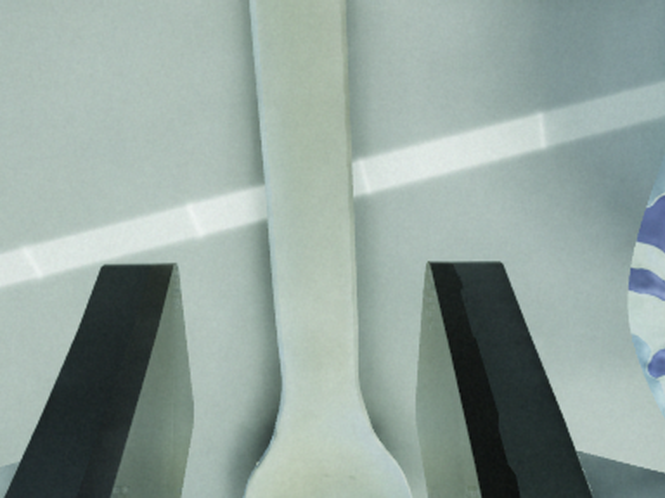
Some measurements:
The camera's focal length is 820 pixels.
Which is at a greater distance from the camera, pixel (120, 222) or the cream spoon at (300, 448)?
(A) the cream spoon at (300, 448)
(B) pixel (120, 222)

A

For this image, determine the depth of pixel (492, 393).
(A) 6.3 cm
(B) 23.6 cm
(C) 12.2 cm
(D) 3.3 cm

A

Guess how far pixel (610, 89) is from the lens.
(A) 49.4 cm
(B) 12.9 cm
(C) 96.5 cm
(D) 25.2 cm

B

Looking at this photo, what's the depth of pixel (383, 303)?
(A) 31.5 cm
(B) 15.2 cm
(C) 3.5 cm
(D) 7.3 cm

B

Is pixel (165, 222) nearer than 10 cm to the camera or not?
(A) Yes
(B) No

B

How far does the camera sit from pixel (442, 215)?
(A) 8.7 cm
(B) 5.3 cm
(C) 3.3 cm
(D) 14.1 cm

D

